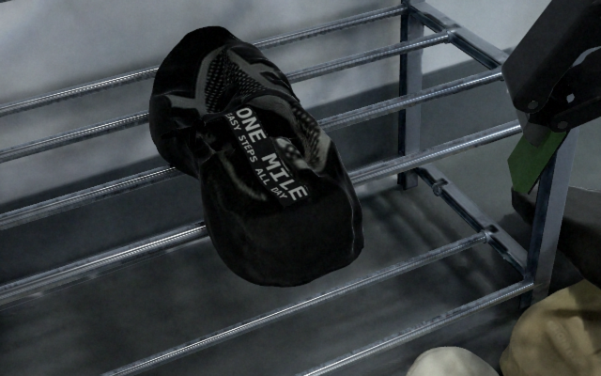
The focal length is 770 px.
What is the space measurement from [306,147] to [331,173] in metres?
0.035

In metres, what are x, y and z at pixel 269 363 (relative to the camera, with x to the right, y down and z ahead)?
(-0.024, 0.140, 0.615)

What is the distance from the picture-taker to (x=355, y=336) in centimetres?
63.3

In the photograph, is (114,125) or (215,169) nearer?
(215,169)

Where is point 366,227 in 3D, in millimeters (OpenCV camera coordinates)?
(64, 39, 743)

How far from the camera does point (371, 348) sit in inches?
22.38

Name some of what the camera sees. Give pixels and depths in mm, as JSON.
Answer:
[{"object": "metal shoe rack", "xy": [543, 260], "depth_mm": 601}]

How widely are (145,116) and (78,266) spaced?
0.515 ft

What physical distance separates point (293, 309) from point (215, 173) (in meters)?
0.220

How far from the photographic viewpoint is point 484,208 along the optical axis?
0.757m

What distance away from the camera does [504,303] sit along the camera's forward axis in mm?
653

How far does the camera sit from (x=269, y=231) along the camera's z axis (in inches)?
15.20

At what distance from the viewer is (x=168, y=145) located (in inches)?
19.06

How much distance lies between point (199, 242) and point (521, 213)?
0.299 metres

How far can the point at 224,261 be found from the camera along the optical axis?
411 mm

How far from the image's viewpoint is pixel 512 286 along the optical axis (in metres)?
0.611

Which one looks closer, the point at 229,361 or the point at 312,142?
the point at 312,142
